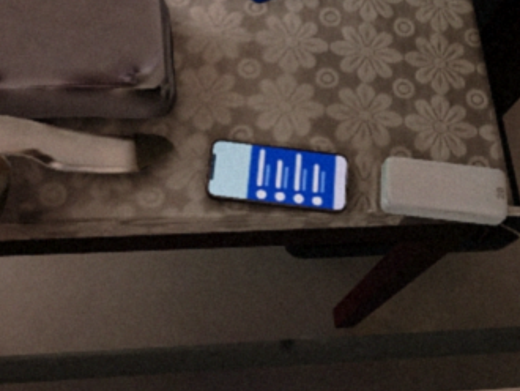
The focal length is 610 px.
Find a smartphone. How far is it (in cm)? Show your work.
Pixel: (300, 167)
Opposite edges: (208, 168), (348, 185)
Apparent size = sqrt((348 - 208)**2 + (185 - 168)**2) = 141 px
Real size ~ 16.7 cm
Distance = focal length * real size / apparent size = 610 * 16.7 / 141 = 72.2 cm
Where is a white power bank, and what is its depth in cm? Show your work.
Pixel: (413, 196)
Opposite edges: (381, 183), (507, 198)
Apparent size = sqrt((507 - 381)**2 + (198 - 183)**2) = 127 px
Real size ~ 15.2 cm
Distance = focal length * real size / apparent size = 610 * 15.2 / 127 = 73.0 cm
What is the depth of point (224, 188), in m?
0.717
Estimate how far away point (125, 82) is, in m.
0.689
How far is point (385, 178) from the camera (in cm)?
72.9
